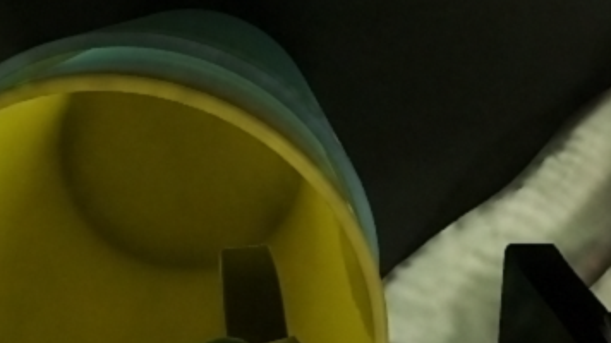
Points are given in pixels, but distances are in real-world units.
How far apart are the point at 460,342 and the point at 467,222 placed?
1.13 inches

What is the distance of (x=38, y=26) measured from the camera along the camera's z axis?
0.857 ft

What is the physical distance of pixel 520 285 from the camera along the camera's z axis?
0.537ft

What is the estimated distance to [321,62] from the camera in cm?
26.2

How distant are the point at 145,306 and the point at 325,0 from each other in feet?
0.252

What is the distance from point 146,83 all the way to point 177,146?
0.088 meters

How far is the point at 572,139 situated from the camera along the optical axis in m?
0.259

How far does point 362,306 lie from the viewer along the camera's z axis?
0.576ft

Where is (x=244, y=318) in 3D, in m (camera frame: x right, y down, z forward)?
(-0.008, 0.018, 0.148)

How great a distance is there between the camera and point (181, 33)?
0.600 feet

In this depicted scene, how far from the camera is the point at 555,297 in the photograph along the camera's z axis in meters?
0.155

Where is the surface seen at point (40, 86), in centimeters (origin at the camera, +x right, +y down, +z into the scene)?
(-3.6, -1.1, 15.7)

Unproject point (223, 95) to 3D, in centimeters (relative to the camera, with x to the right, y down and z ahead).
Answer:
(-1.1, -1.1, 16.3)

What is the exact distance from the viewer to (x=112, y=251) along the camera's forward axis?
0.818ft

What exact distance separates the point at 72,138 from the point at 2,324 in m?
0.050

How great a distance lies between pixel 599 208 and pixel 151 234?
0.096 m

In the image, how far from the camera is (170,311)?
0.238 meters
